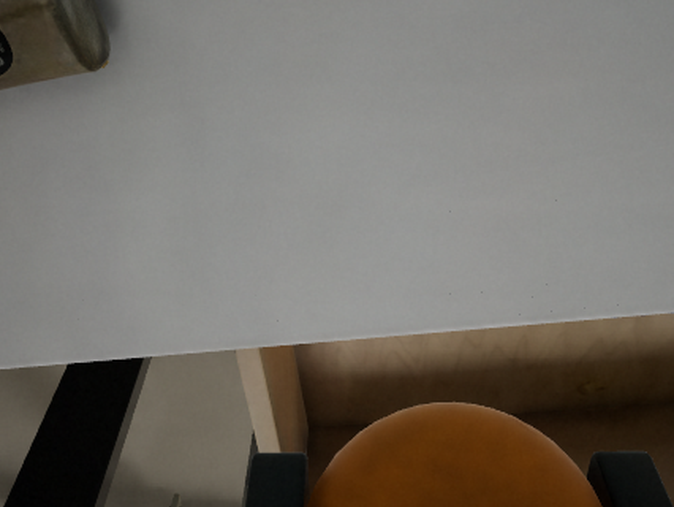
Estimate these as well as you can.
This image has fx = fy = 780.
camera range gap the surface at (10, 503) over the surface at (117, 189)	48cm
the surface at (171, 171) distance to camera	24cm
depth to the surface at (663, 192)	24cm
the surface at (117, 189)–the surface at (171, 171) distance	2cm
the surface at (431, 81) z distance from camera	23cm
